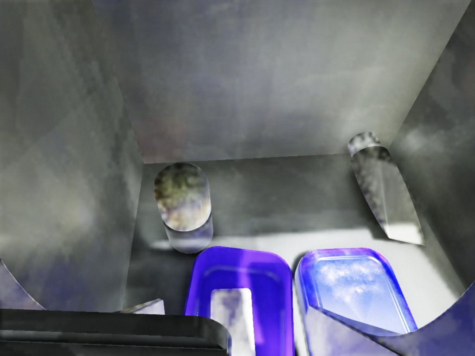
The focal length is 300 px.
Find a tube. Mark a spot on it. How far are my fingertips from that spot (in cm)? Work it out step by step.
Where the fingertips would meet: pixel (235, 308), depth ≈ 15.3 cm
Tube: pixel (383, 181), depth ≈ 24.0 cm
Forward = object depth − fingertip depth = 24.0 − 15.3 = 8.7 cm
Right of the fingertips ≈ 11.7 cm
Down from the fingertips ≈ -6.3 cm
Total distance = √(forward² + right² + down²) = √(8.7² + 11.7² + (-6.3)²) = 15.9 cm
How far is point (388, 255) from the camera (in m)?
0.226
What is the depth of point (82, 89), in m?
0.156
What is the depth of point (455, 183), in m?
0.214
